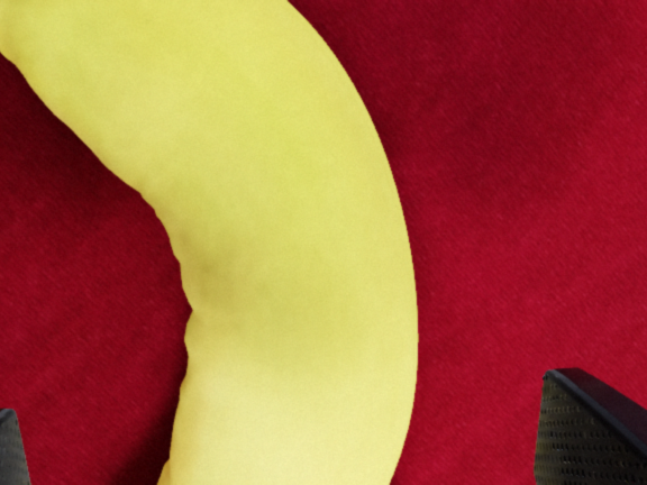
(1) Estimate the distance that separates point <373, 310> and point <550, 20>. Report lengths in mm. Just the number.
Solution: 91
(2) Point <482, 270> — depth? Report lengths in mm. Just the number.
Solution: 184
(3) Check: point <171, 99> nearer than 240 mm to camera?
Solution: yes
(4) Point <390, 156> closer than point <373, 310>?
Solution: no
(5) Distance, point <6, 394> to point <390, 156>? Report lengths in mm. Just the number.
Solution: 111
